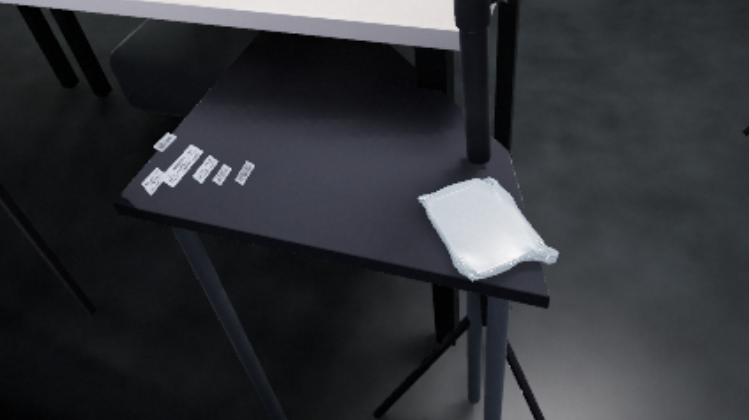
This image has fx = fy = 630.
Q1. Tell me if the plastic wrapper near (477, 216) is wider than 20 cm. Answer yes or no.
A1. No.

